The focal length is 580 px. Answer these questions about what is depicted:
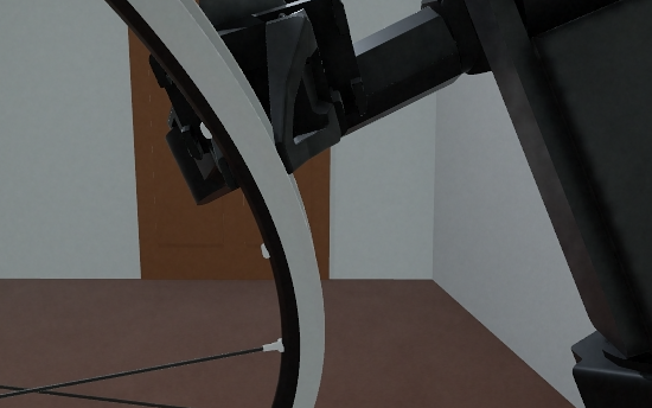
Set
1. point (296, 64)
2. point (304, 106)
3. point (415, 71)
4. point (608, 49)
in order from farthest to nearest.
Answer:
point (415, 71)
point (304, 106)
point (296, 64)
point (608, 49)

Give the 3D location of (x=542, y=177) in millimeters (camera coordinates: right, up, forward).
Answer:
(73, 9, 199)

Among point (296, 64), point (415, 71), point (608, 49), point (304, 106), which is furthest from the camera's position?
point (415, 71)

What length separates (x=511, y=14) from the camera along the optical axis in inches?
6.82

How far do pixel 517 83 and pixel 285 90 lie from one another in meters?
0.097

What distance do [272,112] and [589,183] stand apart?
0.122 m

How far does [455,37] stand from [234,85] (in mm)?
492

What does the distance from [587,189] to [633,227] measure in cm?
1.6

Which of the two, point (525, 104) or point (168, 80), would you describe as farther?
point (168, 80)

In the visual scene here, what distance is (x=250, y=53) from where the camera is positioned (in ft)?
0.913

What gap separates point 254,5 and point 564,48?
174mm

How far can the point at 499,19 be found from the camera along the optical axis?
0.174m

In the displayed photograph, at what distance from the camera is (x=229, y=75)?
0.646 feet

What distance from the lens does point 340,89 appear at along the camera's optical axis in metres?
0.314

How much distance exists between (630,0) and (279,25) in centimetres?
14.9

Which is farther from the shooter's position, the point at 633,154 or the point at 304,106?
the point at 304,106

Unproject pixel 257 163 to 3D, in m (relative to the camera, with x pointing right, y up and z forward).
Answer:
(-0.026, 0.016, 0.220)

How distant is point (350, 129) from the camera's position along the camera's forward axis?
2.188 ft

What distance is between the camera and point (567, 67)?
0.541 ft

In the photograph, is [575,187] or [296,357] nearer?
[575,187]

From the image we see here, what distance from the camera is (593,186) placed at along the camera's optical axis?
0.167 metres

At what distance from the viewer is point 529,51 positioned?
0.568 ft

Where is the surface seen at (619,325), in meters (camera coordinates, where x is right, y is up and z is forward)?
(0.087, -0.036, 0.173)
